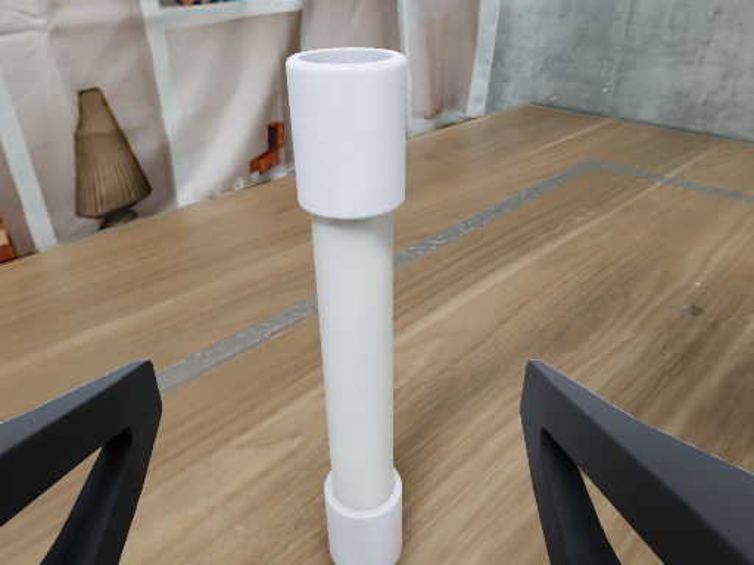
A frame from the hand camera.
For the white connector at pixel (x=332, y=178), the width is 1.3 in.
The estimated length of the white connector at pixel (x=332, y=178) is 2.0 in.
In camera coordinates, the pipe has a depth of 8.4 in.
